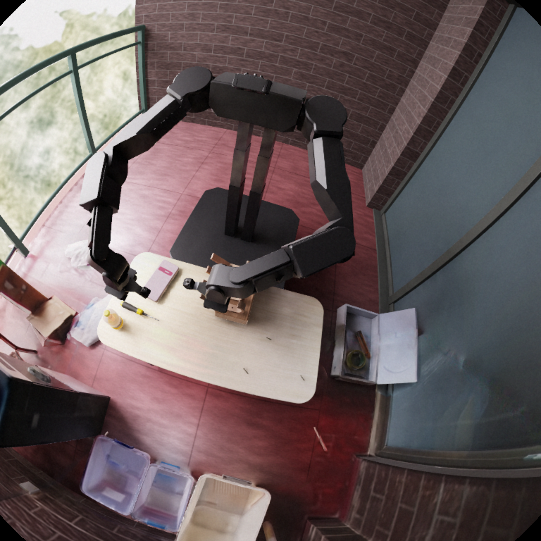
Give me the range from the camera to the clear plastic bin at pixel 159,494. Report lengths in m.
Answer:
It's roughly 0.791 m from the lens.
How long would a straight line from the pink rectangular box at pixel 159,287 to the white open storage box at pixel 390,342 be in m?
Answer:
Somewhere around 1.243 m.
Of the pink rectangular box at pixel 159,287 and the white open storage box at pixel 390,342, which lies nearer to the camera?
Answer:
The pink rectangular box is closest.
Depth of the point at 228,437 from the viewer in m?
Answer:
Somewhere near 1.030 m.
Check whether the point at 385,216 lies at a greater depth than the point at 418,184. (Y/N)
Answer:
Y
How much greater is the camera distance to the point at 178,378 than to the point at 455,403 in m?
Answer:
0.355 m more distance.
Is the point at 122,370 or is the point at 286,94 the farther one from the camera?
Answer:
I'd go with the point at 122,370.
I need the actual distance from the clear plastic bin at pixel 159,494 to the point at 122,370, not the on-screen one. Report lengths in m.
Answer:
They're about 0.673 m apart.
